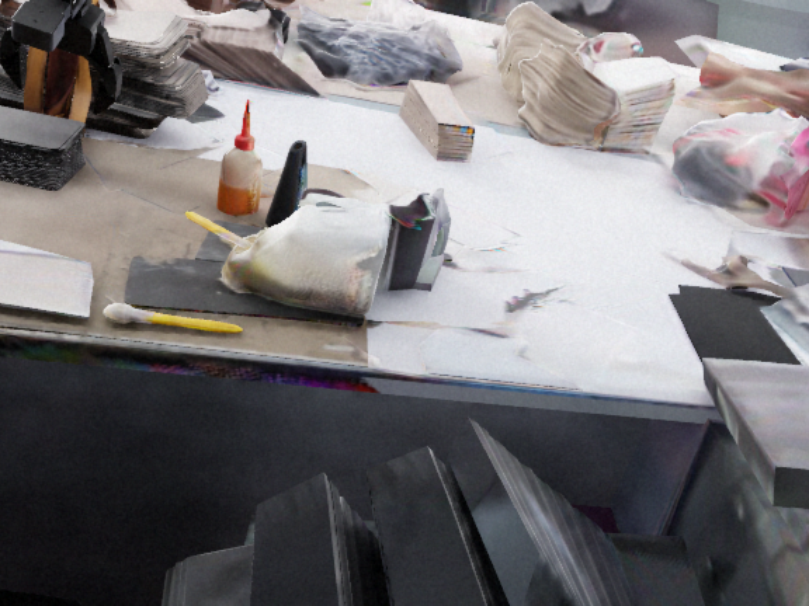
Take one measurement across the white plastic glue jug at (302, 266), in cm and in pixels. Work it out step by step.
Actual size ≈ 12.4 cm
Edges: (297, 302), (313, 206)
Size in pixels = √((313 − 297)² + (302 − 206)²) = 97 px
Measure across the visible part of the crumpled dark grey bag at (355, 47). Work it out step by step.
Actual size ≈ 40.0 cm
Edges: (295, 41), (461, 58)
Size in pixels = √((461 − 295)² + (58 − 41)²) = 167 px
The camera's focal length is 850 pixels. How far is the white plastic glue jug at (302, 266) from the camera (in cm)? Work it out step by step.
Depth = focal length × actual size ÷ size in pixels = 850 × 12.4 ÷ 97 = 108.7 cm
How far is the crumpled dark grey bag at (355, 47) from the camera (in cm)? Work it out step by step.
Depth = focal length × actual size ÷ size in pixels = 850 × 40.0 ÷ 167 = 203.6 cm
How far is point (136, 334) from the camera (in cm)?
96.3
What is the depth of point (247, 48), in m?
1.676
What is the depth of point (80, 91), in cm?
130.4
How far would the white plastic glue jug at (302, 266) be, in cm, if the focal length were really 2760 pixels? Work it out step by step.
Depth = focal length × actual size ÷ size in pixels = 2760 × 12.4 ÷ 97 = 352.8 cm
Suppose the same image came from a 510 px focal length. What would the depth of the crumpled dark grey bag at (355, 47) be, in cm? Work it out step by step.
Depth = focal length × actual size ÷ size in pixels = 510 × 40.0 ÷ 167 = 122.2 cm
